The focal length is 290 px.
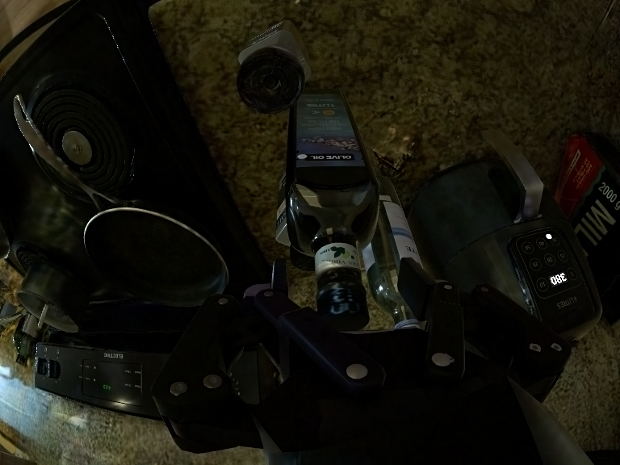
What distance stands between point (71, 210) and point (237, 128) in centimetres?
35.7

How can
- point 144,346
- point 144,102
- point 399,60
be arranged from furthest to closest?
point 144,346 > point 399,60 > point 144,102

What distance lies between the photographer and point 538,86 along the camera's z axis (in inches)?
13.00

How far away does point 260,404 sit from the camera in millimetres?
69

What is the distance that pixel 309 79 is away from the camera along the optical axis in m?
0.348

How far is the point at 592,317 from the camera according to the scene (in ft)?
0.735

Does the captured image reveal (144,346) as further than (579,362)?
Yes

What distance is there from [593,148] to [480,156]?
251 millimetres

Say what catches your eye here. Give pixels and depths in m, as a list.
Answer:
- olive oil bottle [320,149]: 0.244 m
- black frying pan [169,243]: 0.472 m
- air fryer [454,215]: 0.375 m
- pot [56,282]: 0.495 m

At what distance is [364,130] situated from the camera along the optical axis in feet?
1.333

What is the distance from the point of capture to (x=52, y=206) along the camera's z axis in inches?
16.05

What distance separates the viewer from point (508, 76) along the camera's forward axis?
326mm

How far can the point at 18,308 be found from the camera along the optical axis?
861 mm

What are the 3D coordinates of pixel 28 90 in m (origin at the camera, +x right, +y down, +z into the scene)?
(-0.407, -0.205, 0.249)

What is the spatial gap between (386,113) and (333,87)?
8.5 cm

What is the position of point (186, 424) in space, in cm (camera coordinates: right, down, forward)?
(-3.4, 5.2, 6.3)

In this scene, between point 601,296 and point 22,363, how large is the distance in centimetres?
163.6

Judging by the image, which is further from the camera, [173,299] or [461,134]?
[173,299]
